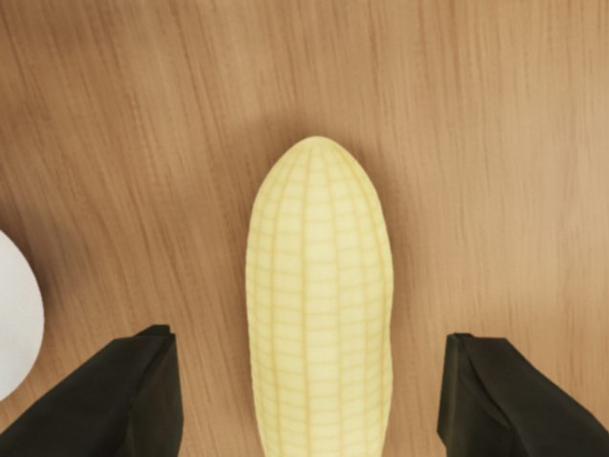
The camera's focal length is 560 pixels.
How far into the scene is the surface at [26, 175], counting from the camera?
14 centimeters.
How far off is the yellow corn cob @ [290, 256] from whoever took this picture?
11 centimeters.
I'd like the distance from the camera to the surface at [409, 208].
14 centimeters.
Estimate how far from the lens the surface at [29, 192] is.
14 centimeters.
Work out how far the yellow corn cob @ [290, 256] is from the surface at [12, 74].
8 centimeters.
